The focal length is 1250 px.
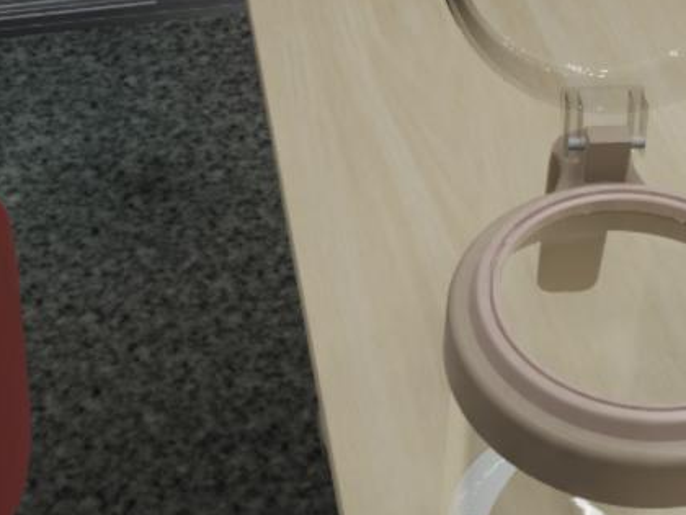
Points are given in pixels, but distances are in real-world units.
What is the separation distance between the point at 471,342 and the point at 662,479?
4.6 cm

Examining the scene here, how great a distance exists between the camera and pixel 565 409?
0.23 m

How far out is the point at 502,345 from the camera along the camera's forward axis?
0.24m

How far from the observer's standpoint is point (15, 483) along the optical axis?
0.452 feet

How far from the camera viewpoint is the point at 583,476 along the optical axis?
0.775 ft

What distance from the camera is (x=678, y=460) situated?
0.23 meters

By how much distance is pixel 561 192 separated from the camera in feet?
0.92

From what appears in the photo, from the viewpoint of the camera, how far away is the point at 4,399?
0.13 metres

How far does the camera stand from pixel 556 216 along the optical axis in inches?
10.74

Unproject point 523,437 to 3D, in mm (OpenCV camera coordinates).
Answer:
(35, 35, 239)

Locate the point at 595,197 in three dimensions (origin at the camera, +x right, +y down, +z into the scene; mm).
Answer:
(56, -13, 274)

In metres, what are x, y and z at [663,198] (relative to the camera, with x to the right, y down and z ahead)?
(0.071, -0.013, 0.273)

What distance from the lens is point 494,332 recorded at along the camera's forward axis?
9.71 inches
